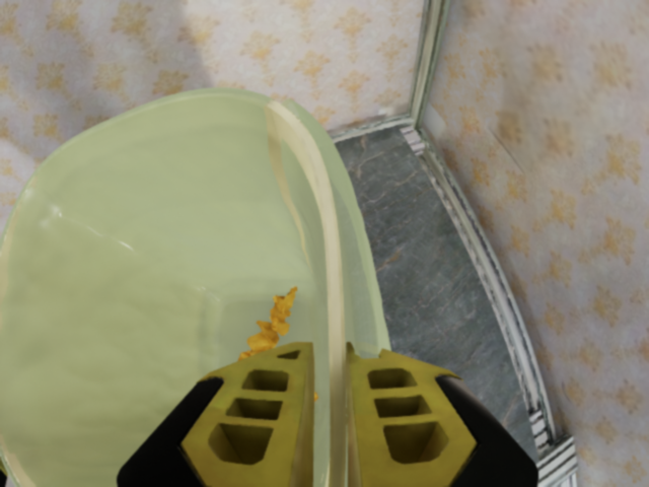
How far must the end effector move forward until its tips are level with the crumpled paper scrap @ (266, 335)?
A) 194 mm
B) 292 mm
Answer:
A)
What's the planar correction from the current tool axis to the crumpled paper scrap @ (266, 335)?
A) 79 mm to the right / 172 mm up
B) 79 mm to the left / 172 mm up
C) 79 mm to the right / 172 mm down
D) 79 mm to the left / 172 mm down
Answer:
D)
